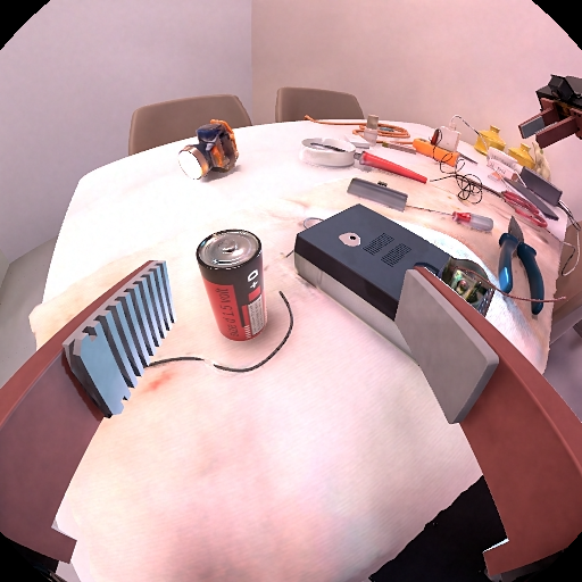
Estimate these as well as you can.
In this image, the depth of the blue handled pliers located at column 505, row 259 is roughly 0.189 m.
Point column 288, row 487 appears at a camera distance of 0.096 m.
Looking through the camera, the small screwdriver located at column 471, row 219 is about 0.245 m away.
The camera sees the dark power bank located at column 549, row 194 at a depth of 0.394 m.
